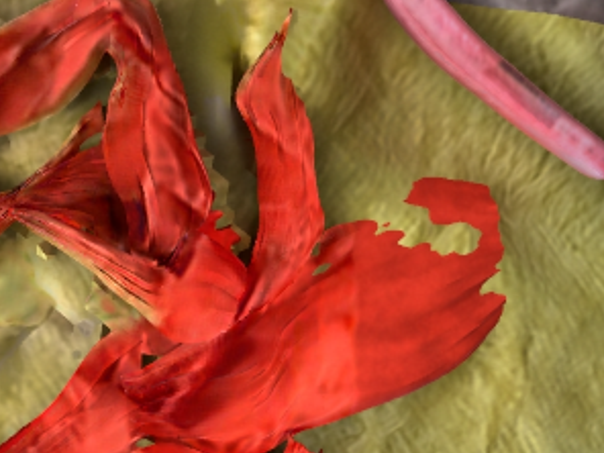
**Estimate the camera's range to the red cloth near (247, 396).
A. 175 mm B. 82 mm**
A.

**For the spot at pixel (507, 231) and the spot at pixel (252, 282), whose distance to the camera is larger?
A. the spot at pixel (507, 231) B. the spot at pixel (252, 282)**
A.

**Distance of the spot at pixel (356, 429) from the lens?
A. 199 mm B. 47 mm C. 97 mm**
A.

